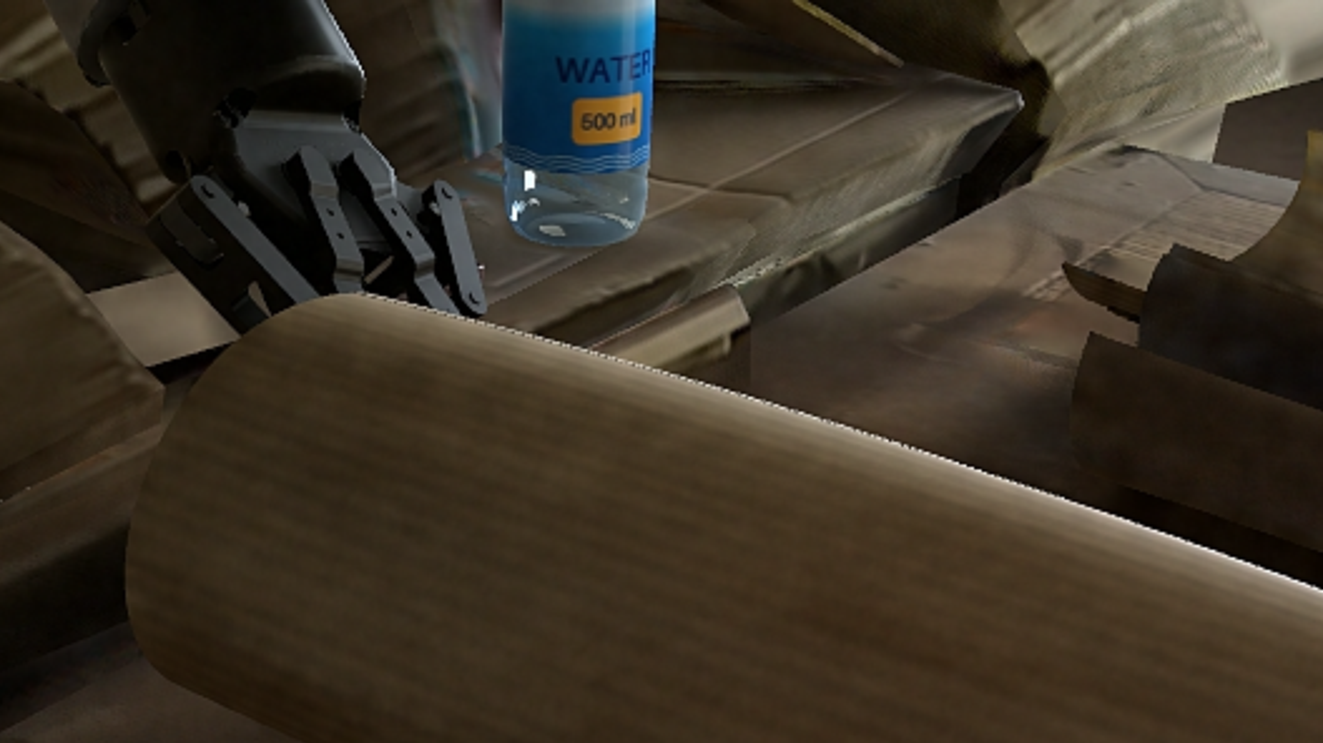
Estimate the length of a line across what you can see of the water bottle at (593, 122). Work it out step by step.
True size ~ 6.3 cm
Edge pixels: (502, 122), (649, 122)
Size in pixels = 649 - 502 = 147 px
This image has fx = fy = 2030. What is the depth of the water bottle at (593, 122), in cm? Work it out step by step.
Depth = focal length * true size / size in pixels = 2030 * 6.3 / 147 = 87.0 cm
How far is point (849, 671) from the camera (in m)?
0.485
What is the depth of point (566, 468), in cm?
53.3
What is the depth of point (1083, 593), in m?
0.484
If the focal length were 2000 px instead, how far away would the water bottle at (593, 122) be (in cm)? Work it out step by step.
Depth = focal length * true size / size in pixels = 2000 * 6.3 / 147 = 85.7 cm
